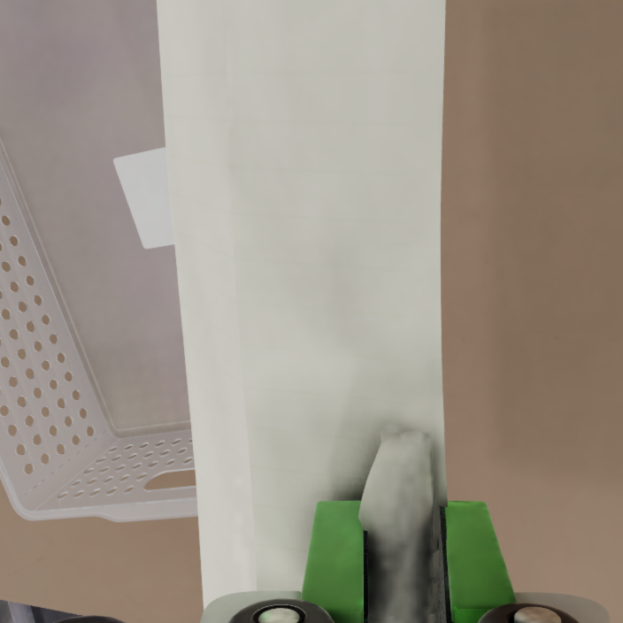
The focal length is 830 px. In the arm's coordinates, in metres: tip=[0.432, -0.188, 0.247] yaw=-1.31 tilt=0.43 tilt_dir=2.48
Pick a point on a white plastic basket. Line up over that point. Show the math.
White plastic basket: at (48, 58)
Going straight down, the gripper lands at: (602, 203)
Gap right in the image ≈ -0.292 m
Gap up in the image ≈ 0.054 m
Image right, in the arm's axes = (cos(yaw), sin(yaw)) = (cos(-1.31), sin(-1.31)) = (0.258, -0.966)
Image up, in the arm's axes = (-sin(yaw), cos(yaw)) = (0.966, 0.258)
Move = gap right · image right + gap up · image up = -0.292 · (0.258, -0.966) + 0.054 · (0.966, 0.258) = (-0.023, 0.296) m
New position = tip + move = (0.432, -0.188) + (-0.023, 0.296) = (0.409, 0.108) m
Distance to move = √((-0.023)² + 0.296²) = 0.297 m
Lined up to begin with (within 0.02 m)? 0.297 ≥ 0.02, so no
